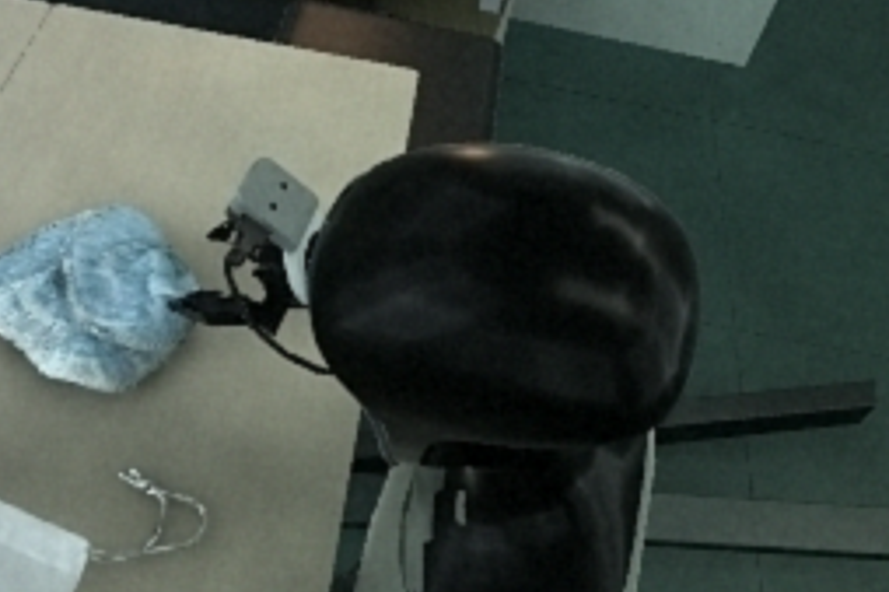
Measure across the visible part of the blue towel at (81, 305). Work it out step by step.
Actual size ≈ 13.5 cm
Opposite edges: (24, 350), (163, 241)
Apparent size = sqrt((163 - 24)^2 + (350 - 241)^2) = 177 px
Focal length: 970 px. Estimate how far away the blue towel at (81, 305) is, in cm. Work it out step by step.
Distance = focal length * actual size / apparent size = 970 * 13.5 / 177 = 74.0 cm
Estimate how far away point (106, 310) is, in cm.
76.2
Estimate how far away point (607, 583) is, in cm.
42.7
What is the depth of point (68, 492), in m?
0.703
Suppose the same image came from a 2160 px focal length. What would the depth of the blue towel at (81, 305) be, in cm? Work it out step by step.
Distance = focal length * actual size / apparent size = 2160 * 13.5 / 177 = 164.7 cm
